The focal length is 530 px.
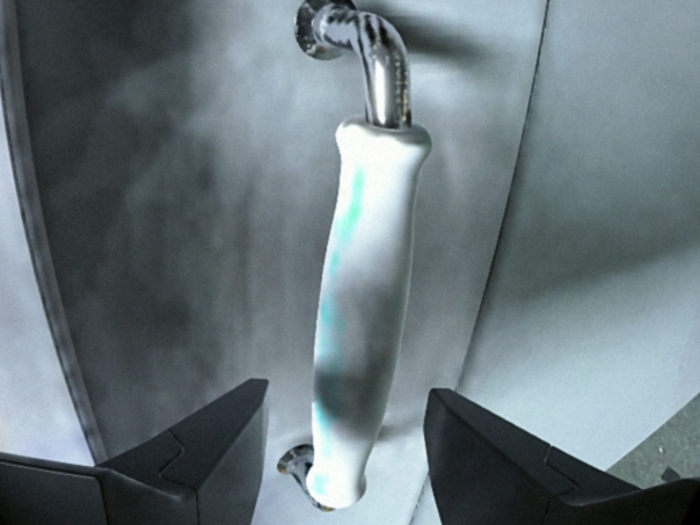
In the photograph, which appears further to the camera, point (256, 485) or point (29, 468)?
point (256, 485)

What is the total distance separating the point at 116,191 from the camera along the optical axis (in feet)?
0.306

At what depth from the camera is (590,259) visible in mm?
206

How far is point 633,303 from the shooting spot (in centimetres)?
25.9

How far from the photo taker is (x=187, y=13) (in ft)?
0.277

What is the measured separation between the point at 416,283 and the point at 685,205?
0.185 metres

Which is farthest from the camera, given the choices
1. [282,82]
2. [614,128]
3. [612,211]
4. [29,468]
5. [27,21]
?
[612,211]

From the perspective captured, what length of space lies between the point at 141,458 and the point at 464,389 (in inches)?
6.29

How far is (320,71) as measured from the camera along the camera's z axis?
104mm

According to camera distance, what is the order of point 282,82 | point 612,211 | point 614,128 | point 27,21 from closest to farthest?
1. point 27,21
2. point 282,82
3. point 614,128
4. point 612,211

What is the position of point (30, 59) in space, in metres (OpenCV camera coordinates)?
(-0.052, -0.035, 0.073)

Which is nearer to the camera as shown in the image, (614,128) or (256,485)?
(256,485)

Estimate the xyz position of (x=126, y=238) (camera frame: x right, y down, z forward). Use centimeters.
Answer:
(-4.4, -0.5, 9.9)

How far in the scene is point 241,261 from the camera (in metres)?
0.116

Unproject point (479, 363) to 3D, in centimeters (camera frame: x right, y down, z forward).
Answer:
(5.0, 3.8, 19.7)

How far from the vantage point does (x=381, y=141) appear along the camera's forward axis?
8.4 centimetres

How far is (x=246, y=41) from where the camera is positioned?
9.3 centimetres

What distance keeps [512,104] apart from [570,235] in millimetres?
72

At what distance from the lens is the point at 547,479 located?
0.207 feet

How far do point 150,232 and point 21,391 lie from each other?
4.0cm

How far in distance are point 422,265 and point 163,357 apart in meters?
0.074

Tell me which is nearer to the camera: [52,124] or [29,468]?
[29,468]
